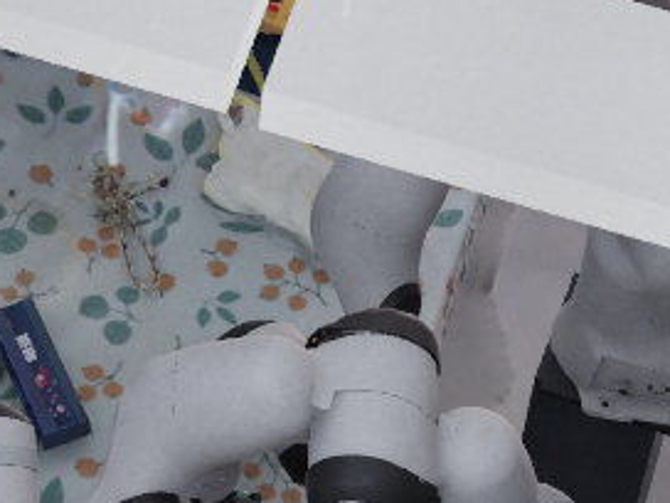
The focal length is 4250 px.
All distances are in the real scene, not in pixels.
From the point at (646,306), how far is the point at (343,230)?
0.50 meters.
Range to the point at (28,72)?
4.71 meters.
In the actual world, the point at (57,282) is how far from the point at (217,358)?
0.84 meters.
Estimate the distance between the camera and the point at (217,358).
3.77 meters.
